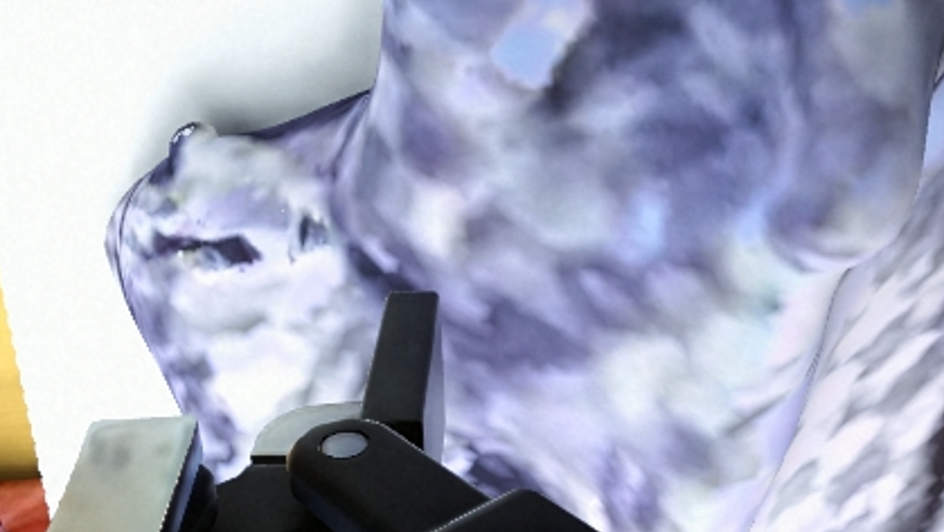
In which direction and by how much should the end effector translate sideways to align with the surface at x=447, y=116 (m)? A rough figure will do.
0.04 left
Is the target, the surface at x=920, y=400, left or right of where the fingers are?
right
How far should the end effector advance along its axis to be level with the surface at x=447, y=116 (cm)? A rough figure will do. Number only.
2
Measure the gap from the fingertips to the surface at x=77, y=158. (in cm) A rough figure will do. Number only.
15
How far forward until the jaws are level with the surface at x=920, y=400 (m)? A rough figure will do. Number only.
0.07
